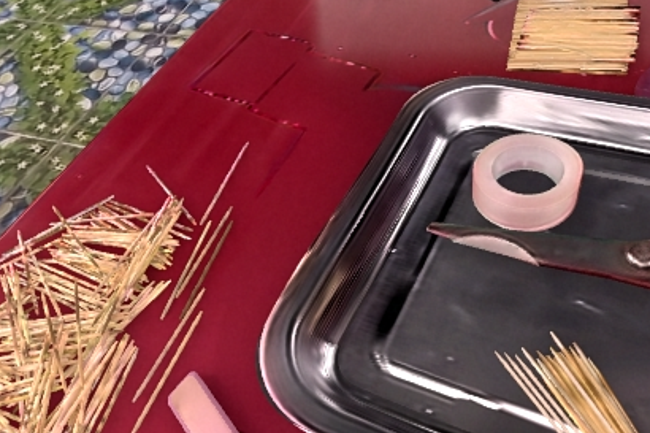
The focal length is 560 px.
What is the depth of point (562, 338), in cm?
21.8
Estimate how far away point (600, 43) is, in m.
0.323
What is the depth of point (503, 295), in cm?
23.4
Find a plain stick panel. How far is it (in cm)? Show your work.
Position in the image: (592, 32)
Endpoints: (523, 34), (638, 34)
Span in the image = 638 - 523 = 115 px
Actual span ≈ 6.4 cm
Depth = focal length · actual span / span in the image = 560 · 6.4 / 115 = 31.2 cm
